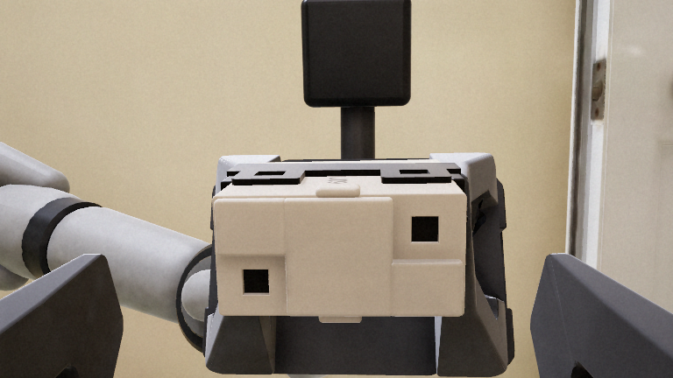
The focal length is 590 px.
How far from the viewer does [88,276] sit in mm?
75

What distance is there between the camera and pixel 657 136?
1.754 ft

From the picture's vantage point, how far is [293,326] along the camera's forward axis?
7.16 inches

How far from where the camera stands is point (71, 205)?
16.31 inches

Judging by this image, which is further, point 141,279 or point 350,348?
point 141,279

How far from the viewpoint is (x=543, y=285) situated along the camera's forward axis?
0.267 ft

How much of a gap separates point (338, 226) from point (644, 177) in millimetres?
527

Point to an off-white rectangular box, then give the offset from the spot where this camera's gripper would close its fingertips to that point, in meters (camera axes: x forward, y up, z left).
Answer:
(384, 236), offset (0.007, 0.007, -0.009)

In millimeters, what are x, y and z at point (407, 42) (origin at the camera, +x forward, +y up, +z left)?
(222, 55, -26)

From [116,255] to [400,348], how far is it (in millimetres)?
247

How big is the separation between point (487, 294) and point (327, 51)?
108mm

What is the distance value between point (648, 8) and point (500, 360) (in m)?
0.476

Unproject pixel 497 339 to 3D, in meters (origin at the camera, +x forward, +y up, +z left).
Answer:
(0.159, -0.040, -0.043)

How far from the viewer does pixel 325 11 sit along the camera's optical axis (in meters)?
0.221

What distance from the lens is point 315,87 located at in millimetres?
227

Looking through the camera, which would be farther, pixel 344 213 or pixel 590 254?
pixel 590 254

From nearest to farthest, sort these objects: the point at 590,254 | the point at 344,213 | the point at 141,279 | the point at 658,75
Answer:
the point at 344,213 < the point at 141,279 < the point at 658,75 < the point at 590,254

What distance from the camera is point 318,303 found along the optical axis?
94 millimetres
